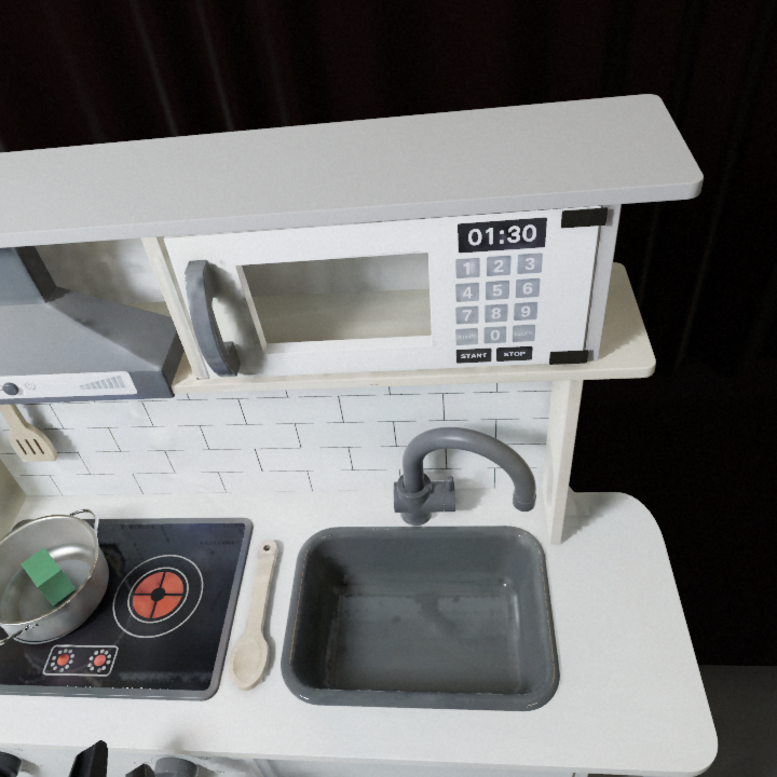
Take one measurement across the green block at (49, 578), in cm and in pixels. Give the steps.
True size ≈ 5.2 cm
Opposite edges: (32, 555), (63, 597)
Size in pixels = √((63 - 32)² + (597 - 555)²) = 52 px
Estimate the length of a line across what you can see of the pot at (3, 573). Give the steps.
True size ≈ 12.3 cm
Opposite edges: (28, 521), (50, 638)
Size in pixels = √((50 - 28)² + (638 - 521)²) = 119 px
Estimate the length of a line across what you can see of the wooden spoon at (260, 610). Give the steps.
True size ≈ 14.4 cm
Opposite edges: (241, 690), (277, 546)
Size in pixels = √((277 - 241)² + (690 - 546)²) = 148 px
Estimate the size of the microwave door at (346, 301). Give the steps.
True size ≈ 25.5 cm
Opposite edges: (189, 312), (591, 284)
Size in pixels = √((591 - 189)² + (312 - 284)²) = 403 px
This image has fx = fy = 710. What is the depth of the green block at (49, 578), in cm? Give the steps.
Distance = focal length × true size / size in pixels = 710 × 5.2 / 52 = 71.0 cm
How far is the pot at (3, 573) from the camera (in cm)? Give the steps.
Distance = focal length × true size / size in pixels = 710 × 12.3 / 119 = 73.4 cm
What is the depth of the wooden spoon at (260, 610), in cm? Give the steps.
Distance = focal length × true size / size in pixels = 710 × 14.4 / 148 = 69.1 cm
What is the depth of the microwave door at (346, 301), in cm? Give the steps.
Distance = focal length × true size / size in pixels = 710 × 25.5 / 403 = 44.9 cm
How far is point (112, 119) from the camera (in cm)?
124.7
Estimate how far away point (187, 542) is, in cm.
74.8
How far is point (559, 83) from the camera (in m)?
1.209
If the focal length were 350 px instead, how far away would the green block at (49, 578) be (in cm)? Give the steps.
Distance = focal length × true size / size in pixels = 350 × 5.2 / 52 = 35.0 cm
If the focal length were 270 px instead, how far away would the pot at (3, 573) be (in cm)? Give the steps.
Distance = focal length × true size / size in pixels = 270 × 12.3 / 119 = 27.9 cm
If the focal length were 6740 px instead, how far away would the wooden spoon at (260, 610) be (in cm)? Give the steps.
Distance = focal length × true size / size in pixels = 6740 × 14.4 / 148 = 655.8 cm
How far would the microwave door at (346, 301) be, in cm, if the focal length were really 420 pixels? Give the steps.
Distance = focal length × true size / size in pixels = 420 × 25.5 / 403 = 26.6 cm
